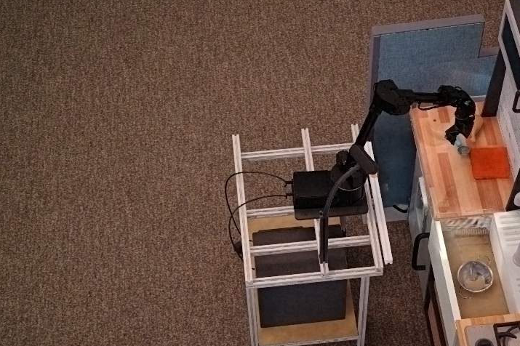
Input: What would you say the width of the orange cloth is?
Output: about 0.11 metres
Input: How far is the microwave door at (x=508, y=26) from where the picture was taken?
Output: about 2.87 metres
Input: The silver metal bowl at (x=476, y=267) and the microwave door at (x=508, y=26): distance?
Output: about 0.67 metres
